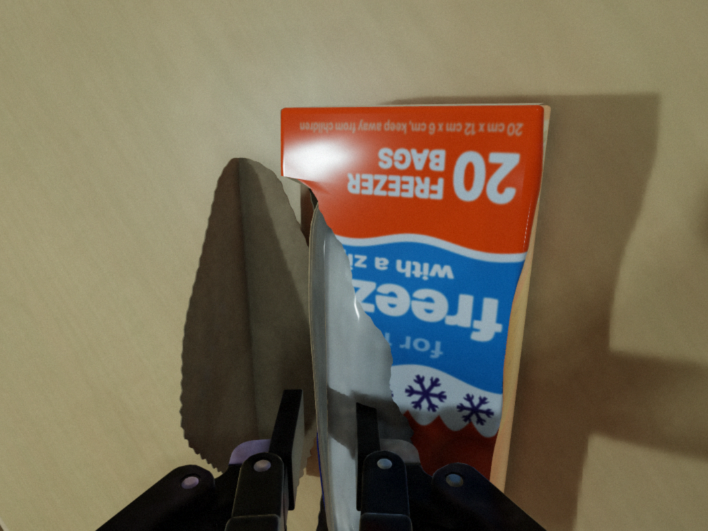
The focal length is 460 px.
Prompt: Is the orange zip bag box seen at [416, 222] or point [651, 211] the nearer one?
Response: orange zip bag box seen at [416, 222]

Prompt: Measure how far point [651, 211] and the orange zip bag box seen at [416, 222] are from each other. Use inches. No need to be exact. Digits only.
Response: 3

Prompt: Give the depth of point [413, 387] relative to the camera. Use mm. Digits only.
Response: 148

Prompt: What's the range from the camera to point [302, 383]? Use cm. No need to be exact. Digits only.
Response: 22

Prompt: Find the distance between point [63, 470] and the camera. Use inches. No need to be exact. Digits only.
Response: 15

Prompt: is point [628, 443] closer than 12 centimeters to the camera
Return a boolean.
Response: false

